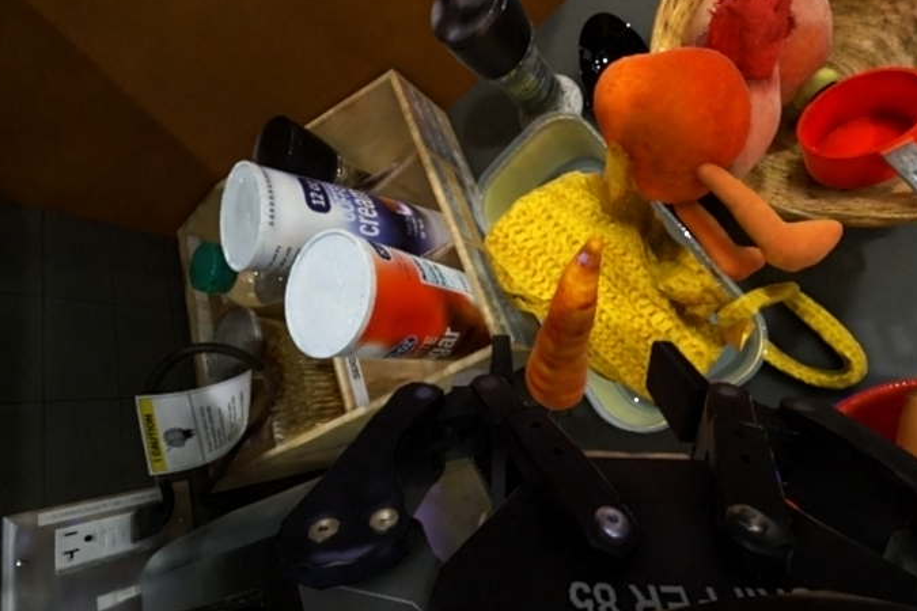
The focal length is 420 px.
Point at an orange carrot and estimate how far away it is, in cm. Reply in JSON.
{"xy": [556, 360], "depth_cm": 21.2}
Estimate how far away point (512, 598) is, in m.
0.065
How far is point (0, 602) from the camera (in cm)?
27.7
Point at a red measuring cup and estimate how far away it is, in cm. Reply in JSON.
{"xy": [890, 109], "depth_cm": 25.4}
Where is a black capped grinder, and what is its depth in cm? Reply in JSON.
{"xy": [488, 26], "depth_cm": 26.5}
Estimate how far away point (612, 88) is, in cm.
22.3
